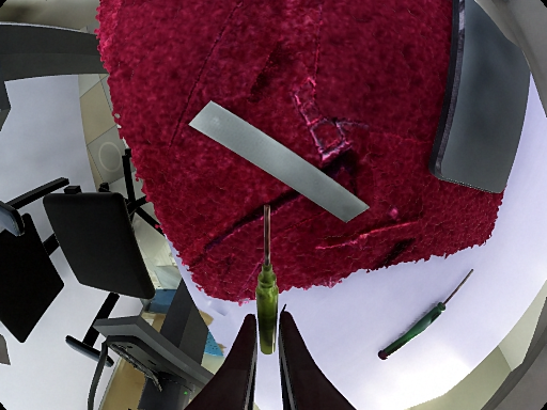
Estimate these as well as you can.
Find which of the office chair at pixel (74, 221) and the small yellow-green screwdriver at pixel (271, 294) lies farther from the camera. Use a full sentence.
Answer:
Comparing how far the office chair at pixel (74, 221) and the small yellow-green screwdriver at pixel (271, 294) are from the camera, the farther is the office chair.
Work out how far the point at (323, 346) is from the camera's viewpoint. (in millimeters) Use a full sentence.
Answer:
The point at (323, 346) has a depth from the camera of 203 millimeters.
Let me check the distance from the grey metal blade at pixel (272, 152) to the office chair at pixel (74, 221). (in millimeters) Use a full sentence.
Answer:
As the crow flies, the grey metal blade at pixel (272, 152) to the office chair at pixel (74, 221) is 853 millimeters.
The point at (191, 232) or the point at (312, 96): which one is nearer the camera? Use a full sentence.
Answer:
The point at (191, 232) and the point at (312, 96) differ in depth, and the closer of them is the point at (312, 96).
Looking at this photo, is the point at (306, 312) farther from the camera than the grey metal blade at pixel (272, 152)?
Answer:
Yes
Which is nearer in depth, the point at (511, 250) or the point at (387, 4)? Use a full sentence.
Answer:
Of the point at (511, 250) and the point at (387, 4), the camera is closer to the point at (387, 4).
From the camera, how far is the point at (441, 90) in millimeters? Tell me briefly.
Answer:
The camera depth at the point at (441, 90) is 92 millimeters.
